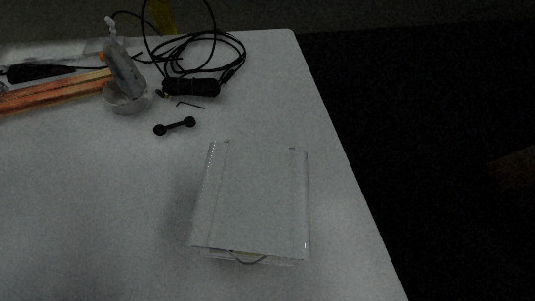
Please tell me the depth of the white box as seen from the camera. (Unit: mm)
181 millimetres.
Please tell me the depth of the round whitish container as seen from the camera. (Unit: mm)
415 millimetres.
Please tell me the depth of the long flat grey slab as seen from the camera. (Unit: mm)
477 millimetres.
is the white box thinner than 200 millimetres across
Yep.
